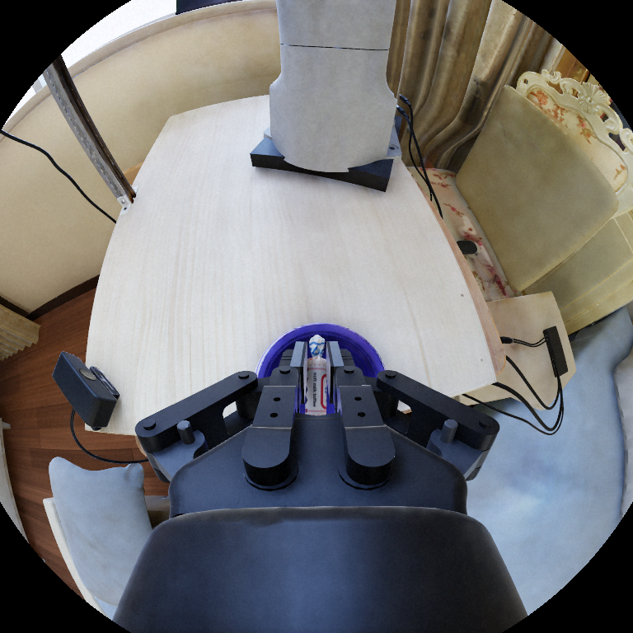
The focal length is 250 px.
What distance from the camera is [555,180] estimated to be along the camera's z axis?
289 millimetres

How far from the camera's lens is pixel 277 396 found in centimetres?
8.4

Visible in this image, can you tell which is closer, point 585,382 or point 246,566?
point 246,566

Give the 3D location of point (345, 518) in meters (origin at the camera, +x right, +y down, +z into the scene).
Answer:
(0.003, 0.024, 0.023)

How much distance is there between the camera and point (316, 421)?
0.262 ft

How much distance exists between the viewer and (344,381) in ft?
0.342

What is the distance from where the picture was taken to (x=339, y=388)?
3.52 inches

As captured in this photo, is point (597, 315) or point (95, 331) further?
point (597, 315)

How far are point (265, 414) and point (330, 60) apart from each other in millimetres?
261

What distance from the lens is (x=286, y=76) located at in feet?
0.550

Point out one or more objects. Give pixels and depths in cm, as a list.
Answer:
- webcam [85, 396]: 13.2 cm

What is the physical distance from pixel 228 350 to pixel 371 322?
0.120 metres

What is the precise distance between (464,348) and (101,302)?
376 millimetres

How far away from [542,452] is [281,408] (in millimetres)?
688

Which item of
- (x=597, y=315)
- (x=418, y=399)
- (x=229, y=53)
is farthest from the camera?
(x=597, y=315)

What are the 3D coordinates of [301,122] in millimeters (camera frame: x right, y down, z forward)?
(-16, -200, 207)

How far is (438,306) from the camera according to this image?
0.696 ft

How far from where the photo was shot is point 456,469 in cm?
5.4
